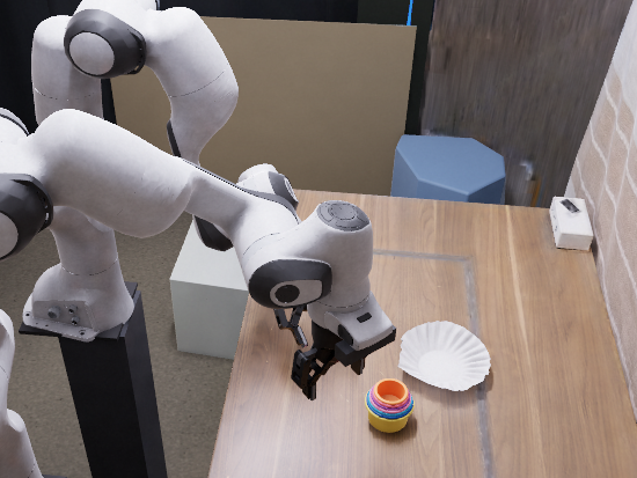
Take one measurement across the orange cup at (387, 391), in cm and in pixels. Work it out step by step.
Actual span: about 5.8 cm
Edge pixels: (374, 391), (407, 391)
Span in the image = 407 - 374 = 33 px
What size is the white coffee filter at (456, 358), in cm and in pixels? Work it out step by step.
Actual span: about 17.1 cm
Edge pixels: (400, 339), (488, 369)
Span in the image = sqrt((488 - 400)^2 + (369 - 339)^2) = 93 px
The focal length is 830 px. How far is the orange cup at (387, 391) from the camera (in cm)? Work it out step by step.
Distance from the camera = focal length * actual span / span in the image = 830 * 5.8 / 33 = 145.9 cm
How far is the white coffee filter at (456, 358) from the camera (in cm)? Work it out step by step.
Distance from the camera = focal length * actual span / span in the image = 830 * 17.1 / 93 = 152.6 cm
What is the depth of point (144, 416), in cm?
189.2
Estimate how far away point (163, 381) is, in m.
2.766
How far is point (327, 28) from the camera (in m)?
2.949
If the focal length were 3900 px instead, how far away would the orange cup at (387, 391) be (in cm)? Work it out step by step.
Distance from the camera = focal length * actual span / span in the image = 3900 * 5.8 / 33 = 685.5 cm
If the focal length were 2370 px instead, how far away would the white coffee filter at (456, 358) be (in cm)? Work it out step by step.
Distance from the camera = focal length * actual span / span in the image = 2370 * 17.1 / 93 = 435.8 cm
